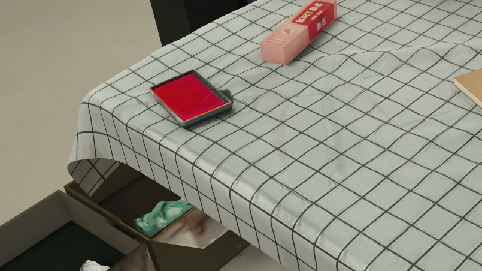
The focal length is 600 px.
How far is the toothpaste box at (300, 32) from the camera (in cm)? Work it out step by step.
Real span ~ 5.8 cm
Edges: (288, 18), (309, 43)
Span in the image = sqrt((309 - 288)**2 + (43 - 18)**2) = 33 px
Depth = focal length * real span / span in the image = 600 * 5.8 / 33 = 105.5 cm
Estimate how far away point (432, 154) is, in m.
0.808
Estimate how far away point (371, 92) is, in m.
0.925
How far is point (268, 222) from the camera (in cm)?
77.3
